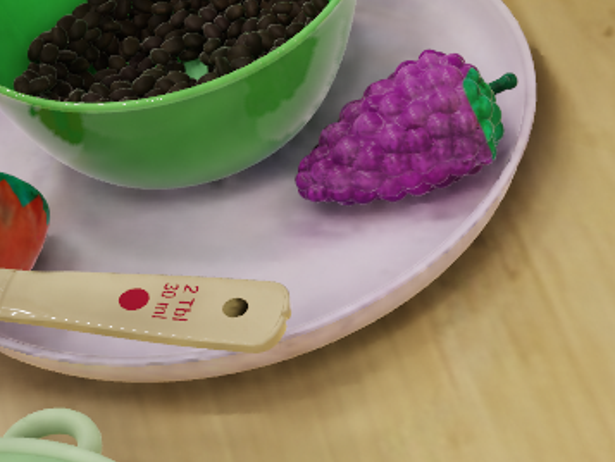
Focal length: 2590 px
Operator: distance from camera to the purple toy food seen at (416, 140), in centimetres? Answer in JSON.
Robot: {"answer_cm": 90.5}
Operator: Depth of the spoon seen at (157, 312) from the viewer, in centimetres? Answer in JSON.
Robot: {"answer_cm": 82.3}
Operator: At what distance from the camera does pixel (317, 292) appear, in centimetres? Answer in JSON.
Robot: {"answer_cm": 90.3}
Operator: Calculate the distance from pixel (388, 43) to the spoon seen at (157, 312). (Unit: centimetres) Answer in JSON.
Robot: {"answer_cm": 21.6}
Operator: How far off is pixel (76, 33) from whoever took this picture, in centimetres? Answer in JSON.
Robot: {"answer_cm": 100.5}
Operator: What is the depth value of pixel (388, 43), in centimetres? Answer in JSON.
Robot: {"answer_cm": 99.9}
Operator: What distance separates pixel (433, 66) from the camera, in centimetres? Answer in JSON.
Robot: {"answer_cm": 91.4}
